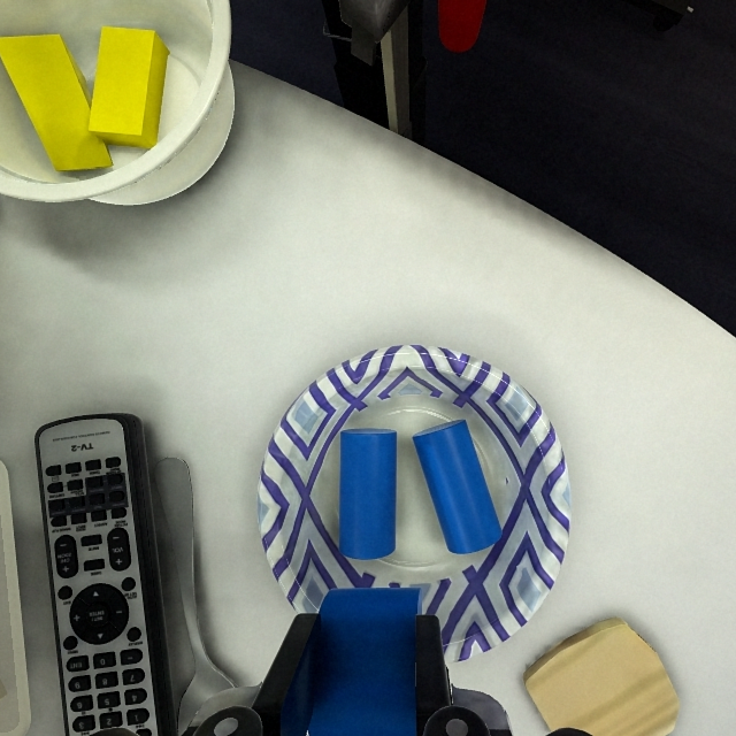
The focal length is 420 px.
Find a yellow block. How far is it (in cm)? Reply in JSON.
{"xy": [120, 68], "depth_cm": 22.8}
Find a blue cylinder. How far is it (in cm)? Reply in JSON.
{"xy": [373, 536], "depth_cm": 20.2}
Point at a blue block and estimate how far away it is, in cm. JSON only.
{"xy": [450, 483], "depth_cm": 20.1}
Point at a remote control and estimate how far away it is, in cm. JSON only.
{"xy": [97, 533], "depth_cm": 21.4}
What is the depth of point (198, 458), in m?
0.236
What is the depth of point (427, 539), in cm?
22.8
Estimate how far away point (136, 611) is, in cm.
21.2
